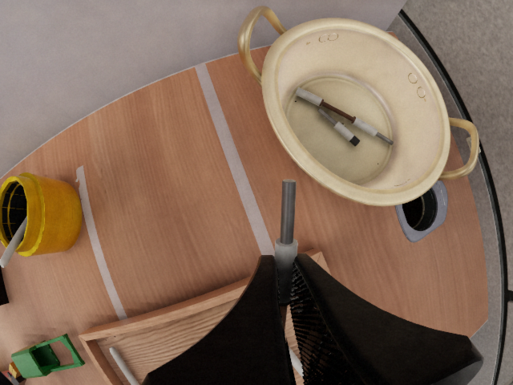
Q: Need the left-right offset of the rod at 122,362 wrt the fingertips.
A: My estimate is 14.8 cm left.
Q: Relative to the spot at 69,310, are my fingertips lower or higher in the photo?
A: The fingertips are higher in the photo.
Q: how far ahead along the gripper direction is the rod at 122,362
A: Still 3.5 cm.
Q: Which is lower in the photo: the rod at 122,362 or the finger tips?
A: The rod at 122,362 is lower in the photo.
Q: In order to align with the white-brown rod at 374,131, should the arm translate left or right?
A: The white-brown rod at 374,131? right.
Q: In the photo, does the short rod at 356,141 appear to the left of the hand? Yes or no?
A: no
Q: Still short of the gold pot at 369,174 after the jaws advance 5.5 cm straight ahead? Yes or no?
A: yes
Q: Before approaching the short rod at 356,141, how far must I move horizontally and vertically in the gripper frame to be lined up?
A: In the gripper's own frame, pointing the fingers straight at the short rod at 356,141 calls for a shift of 8.4 cm right and 4.4 cm up.
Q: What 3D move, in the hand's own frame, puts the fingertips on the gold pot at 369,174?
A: It's 9.9 cm right, 1.3 cm up and 12.9 cm forward.
